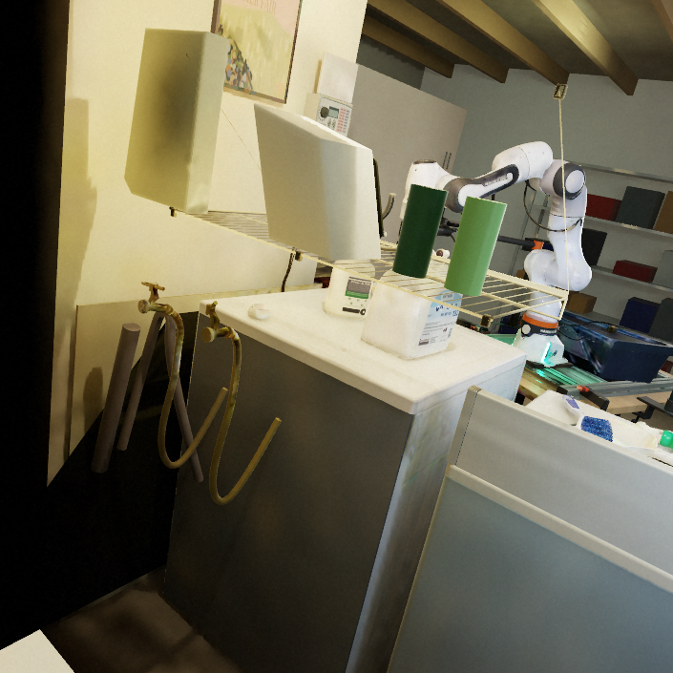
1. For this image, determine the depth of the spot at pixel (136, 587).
6.1 feet.
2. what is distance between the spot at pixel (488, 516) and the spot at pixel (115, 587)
4.3 feet.
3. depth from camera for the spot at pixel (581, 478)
3.3 feet.
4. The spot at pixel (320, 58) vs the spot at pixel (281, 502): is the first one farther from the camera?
Yes.
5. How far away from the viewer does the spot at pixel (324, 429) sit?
4.4 feet.
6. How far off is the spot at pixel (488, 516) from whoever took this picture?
3.6 feet.
